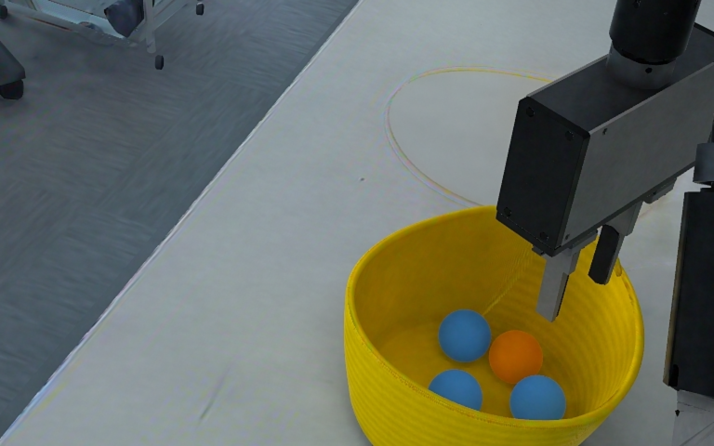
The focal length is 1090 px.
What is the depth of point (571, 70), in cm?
116.0
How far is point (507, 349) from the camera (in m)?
0.793
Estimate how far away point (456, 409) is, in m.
0.670
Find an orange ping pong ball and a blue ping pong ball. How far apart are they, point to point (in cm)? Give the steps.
Orange ping pong ball: pixel (518, 350), depth ~ 79.1 cm
Blue ping pong ball: pixel (474, 340), depth ~ 80.2 cm
Gap across the image ~ 3.1 cm
Depth gap = 80.2 - 79.1 = 1.1 cm
Straight-line distance = sqrt(gap across the image**2 + depth gap**2) = sqrt(3.1**2 + 1.1**2) = 3.3 cm
